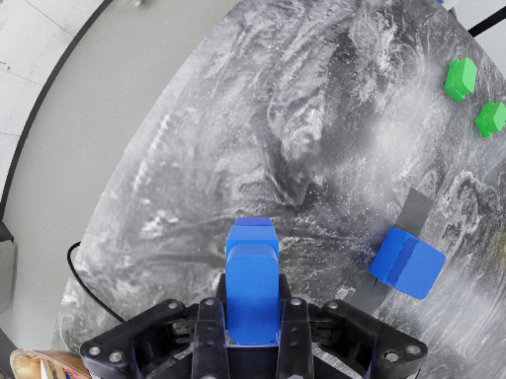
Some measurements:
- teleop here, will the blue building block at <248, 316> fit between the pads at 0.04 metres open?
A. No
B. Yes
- B.
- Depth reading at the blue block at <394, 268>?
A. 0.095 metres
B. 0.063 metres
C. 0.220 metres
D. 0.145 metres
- C.
